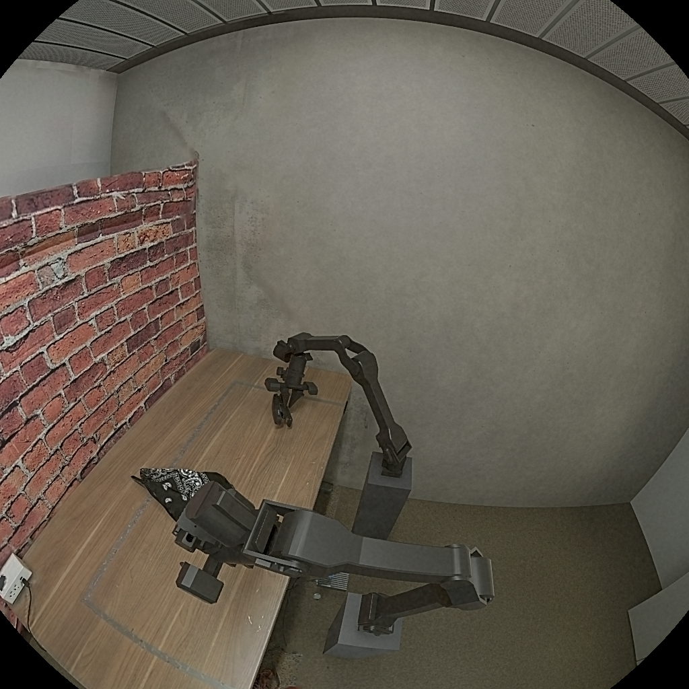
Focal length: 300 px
Give me the range from the camera to the spot at (146, 486). (in cm) 67.7
Guess how far the spot at (513, 418) is from the lens. (in cm) 132.0
I'm wondering how far the spot at (455, 645) is from the spot at (561, 406). (in cm) 134.6
Tell me the distance from the viewpoint to the spot at (455, 645). (in cm) 86.2
